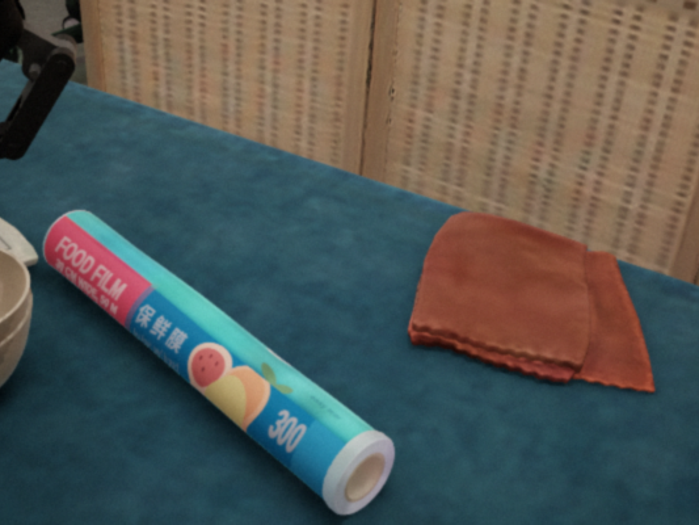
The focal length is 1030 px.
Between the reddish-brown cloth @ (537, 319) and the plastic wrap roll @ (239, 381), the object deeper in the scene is the reddish-brown cloth.
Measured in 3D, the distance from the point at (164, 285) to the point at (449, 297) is 200 mm.
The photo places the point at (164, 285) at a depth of 662 mm.
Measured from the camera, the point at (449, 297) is 727 mm away.
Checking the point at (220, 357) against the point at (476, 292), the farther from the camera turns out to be the point at (476, 292).
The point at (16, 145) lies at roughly 475 mm from the camera.
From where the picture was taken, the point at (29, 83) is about 476 mm away.
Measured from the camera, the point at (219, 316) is 641 mm away.
